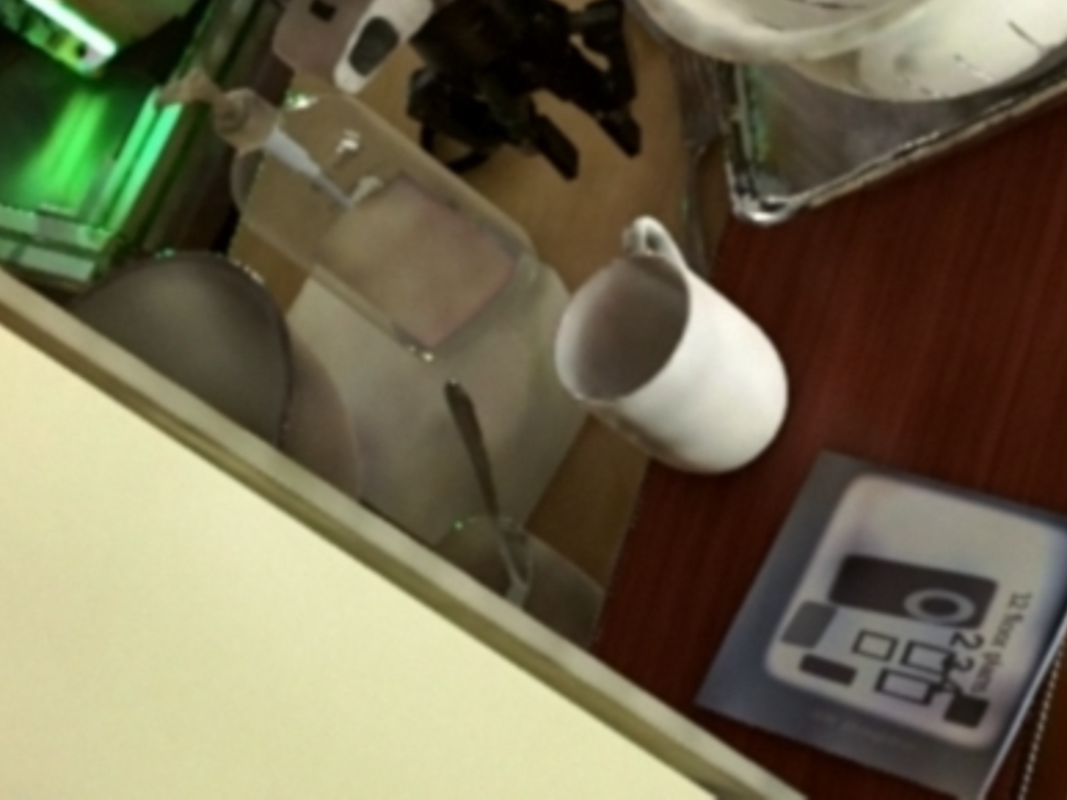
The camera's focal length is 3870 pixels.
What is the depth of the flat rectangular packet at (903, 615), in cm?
177.2
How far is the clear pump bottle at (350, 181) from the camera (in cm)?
218.5
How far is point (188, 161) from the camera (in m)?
2.633
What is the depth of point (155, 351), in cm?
234.3
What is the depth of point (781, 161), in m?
1.933
